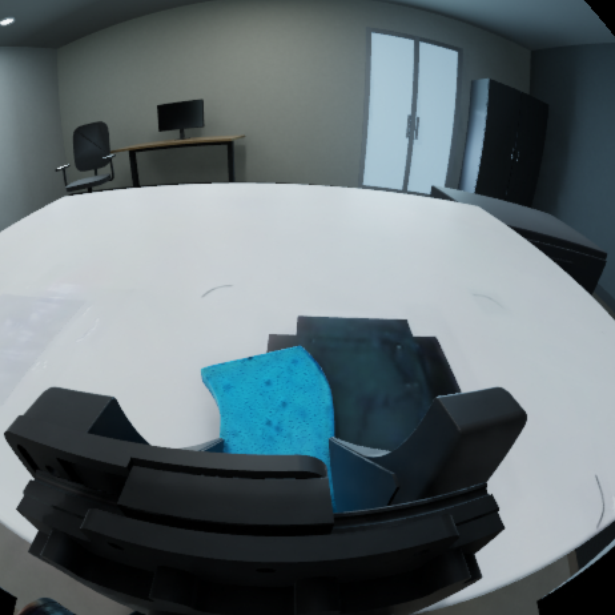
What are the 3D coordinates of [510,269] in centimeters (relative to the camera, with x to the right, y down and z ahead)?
(32.7, -5.5, 39.7)

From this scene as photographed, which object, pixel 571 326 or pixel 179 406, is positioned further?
pixel 571 326

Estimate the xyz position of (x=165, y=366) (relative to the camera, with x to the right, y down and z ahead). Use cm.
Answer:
(-10.5, 4.6, 20.2)

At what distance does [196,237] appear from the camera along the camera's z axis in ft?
1.309

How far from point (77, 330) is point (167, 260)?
0.497ft

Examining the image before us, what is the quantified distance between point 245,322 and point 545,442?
0.271m

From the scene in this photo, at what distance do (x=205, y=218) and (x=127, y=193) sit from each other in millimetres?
373

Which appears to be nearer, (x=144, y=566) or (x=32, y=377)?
(x=144, y=566)

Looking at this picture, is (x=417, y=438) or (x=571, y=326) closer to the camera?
(x=417, y=438)

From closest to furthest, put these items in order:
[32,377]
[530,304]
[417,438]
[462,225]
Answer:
[417,438] < [32,377] < [530,304] < [462,225]

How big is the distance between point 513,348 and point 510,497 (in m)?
0.158

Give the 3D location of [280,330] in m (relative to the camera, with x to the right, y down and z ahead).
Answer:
(-0.023, 0.020, 0.249)

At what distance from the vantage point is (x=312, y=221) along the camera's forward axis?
476mm

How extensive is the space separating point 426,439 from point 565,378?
0.930 ft

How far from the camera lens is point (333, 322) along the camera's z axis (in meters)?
0.263

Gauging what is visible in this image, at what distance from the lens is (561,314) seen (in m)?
0.303

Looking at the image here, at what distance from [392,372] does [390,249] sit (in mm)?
235

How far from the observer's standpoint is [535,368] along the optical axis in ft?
0.737

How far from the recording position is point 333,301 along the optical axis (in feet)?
0.952

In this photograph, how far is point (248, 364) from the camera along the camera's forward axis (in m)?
0.174

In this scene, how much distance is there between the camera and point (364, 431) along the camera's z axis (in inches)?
6.88

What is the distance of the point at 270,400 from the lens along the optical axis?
15.9cm

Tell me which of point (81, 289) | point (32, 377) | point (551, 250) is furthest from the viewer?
point (551, 250)
